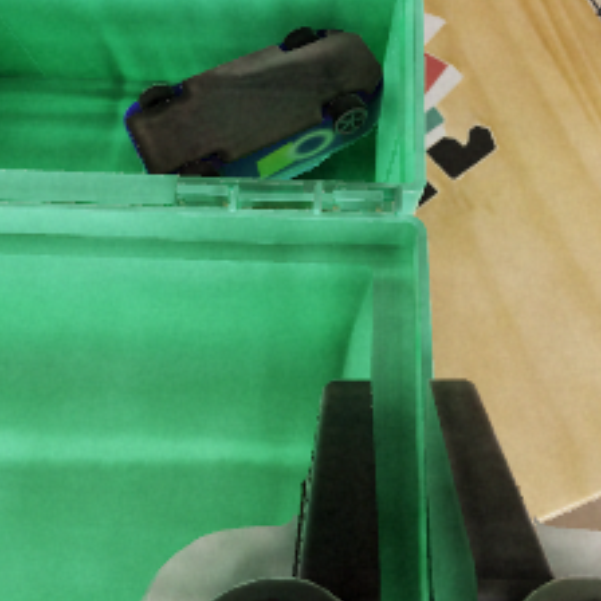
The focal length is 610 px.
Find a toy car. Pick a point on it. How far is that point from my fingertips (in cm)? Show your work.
Where the fingertips would meet: pixel (401, 449), depth ~ 8.3 cm
Toy car: pixel (293, 81), depth ~ 15.9 cm
Forward = object depth - fingertip depth = 15.9 - 8.3 = 7.6 cm
Right of the fingertips ~ -2.4 cm
Down from the fingertips ~ -7.1 cm
Distance = sqrt(forward**2 + right**2 + down**2) = sqrt(7.6**2 + (-2.4)**2 + (-7.1)**2) = 10.7 cm
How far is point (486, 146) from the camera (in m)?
0.192
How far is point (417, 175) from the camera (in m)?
0.113
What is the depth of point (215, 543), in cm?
5.3
